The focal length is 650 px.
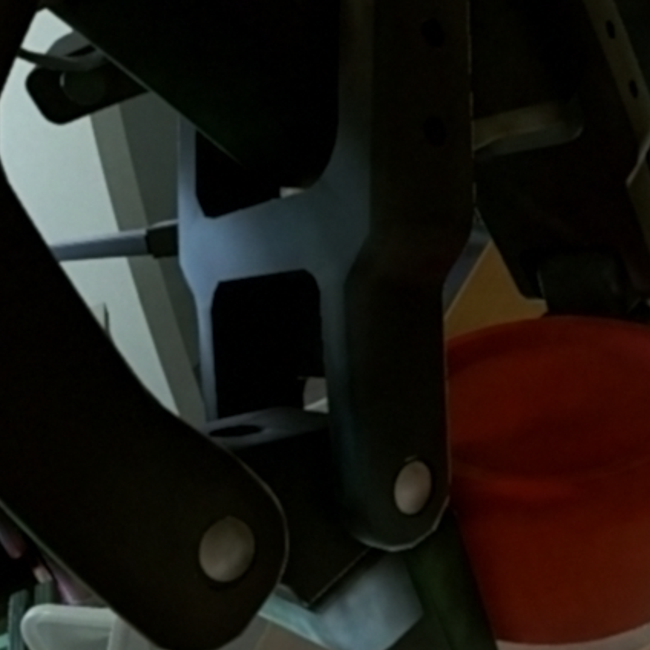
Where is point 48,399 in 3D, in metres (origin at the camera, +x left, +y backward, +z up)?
(0.016, -0.036, -0.004)

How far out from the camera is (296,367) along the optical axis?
0.07 metres

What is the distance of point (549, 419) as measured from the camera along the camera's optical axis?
0.254 feet

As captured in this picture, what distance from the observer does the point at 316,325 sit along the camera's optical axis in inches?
2.79

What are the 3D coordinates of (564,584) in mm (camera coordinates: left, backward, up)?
(-25, -61, -27)

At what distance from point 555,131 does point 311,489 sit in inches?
2.53

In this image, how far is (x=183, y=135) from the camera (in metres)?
0.07

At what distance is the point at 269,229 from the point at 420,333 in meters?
0.02

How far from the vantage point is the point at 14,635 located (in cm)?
36.8

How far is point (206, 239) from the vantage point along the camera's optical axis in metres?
0.07

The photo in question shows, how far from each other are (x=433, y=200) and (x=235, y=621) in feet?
0.12

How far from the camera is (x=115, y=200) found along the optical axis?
1.65m

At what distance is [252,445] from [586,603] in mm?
40

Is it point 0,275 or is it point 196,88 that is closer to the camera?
point 0,275

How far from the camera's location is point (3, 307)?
0.03 metres

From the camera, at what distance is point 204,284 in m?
0.07

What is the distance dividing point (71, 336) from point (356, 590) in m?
0.04

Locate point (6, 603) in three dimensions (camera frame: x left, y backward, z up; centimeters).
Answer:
(27.3, -46.4, -21.3)

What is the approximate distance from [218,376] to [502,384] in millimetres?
41
